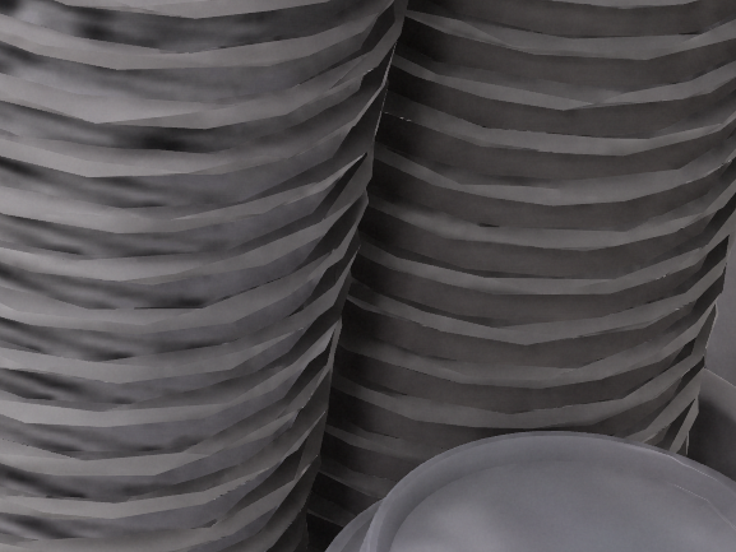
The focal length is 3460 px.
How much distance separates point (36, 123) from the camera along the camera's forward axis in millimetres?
489

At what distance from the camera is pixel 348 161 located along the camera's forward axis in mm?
515

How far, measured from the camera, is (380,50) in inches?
19.98

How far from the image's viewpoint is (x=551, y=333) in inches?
22.64

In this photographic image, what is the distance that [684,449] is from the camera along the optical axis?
0.630 m

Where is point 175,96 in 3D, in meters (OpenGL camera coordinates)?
(-0.027, 0.025, -0.486)

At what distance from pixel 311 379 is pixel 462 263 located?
0.039 meters

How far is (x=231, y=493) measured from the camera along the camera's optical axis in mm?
545

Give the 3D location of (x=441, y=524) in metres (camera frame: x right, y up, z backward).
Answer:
(0.012, -0.039, -0.548)

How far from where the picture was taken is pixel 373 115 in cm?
52.5

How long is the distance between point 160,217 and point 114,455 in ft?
0.151

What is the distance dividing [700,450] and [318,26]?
20.5cm

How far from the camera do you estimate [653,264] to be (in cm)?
57.7

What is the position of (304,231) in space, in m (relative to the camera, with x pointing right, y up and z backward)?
(-0.009, 0.007, -0.514)

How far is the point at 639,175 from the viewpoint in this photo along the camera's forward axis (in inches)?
22.20
